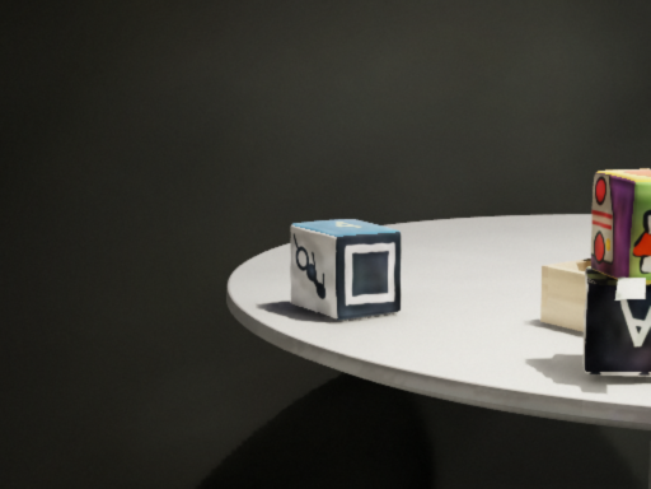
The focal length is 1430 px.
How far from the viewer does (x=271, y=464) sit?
2092 millimetres

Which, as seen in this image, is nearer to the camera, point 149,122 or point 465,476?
point 149,122

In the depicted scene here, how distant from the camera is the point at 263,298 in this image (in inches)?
56.79

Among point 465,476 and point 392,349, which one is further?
point 465,476

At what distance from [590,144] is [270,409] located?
638 millimetres

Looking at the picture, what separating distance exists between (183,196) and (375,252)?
2.249 ft

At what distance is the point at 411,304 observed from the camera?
141.7 centimetres

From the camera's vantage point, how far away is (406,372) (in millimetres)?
1168

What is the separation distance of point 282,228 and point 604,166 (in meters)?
0.531

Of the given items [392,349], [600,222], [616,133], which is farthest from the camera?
[616,133]

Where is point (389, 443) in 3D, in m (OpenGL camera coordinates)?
(0.097, -0.300, -2.156)

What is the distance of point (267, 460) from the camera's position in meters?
2.088

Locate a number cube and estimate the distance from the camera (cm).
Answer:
(331, 265), 132.7 cm

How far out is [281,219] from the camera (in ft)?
6.680

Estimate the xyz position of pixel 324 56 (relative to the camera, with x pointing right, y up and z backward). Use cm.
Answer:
(-0.1, 26.5, -202.0)

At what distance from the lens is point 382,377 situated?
3.889ft

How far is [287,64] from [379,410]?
536mm

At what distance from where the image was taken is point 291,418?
2.091 meters
